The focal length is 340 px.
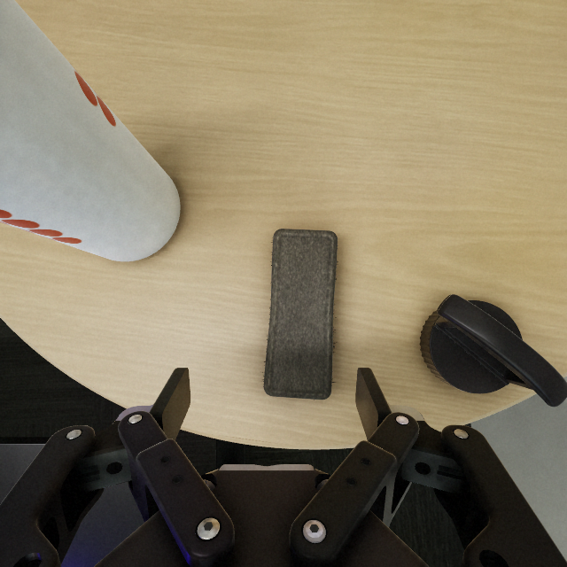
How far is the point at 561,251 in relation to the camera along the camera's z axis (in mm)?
275

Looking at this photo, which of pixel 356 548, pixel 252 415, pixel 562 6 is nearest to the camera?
pixel 356 548

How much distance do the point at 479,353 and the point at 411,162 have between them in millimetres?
165

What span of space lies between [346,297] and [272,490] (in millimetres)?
195

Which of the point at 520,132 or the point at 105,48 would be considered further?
the point at 105,48

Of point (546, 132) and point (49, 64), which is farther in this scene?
point (546, 132)

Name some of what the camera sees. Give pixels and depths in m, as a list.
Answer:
- dark grey whiteboard eraser [313,273]: 0.253 m
- black lid [488,354]: 0.244 m

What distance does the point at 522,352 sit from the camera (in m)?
0.202

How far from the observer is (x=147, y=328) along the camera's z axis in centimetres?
28.3

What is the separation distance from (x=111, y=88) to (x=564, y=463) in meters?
0.834

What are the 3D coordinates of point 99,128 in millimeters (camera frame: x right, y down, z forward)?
(-93, -79, 171)

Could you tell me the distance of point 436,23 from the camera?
30.4 cm

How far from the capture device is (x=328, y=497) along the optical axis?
89mm

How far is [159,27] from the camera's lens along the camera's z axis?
316 mm

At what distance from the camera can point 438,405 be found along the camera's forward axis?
0.265 meters

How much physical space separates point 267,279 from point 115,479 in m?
0.184

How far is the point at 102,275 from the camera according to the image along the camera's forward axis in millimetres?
290

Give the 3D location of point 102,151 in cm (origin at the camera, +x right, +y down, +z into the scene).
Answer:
(-9.4, -6.9, 17.5)
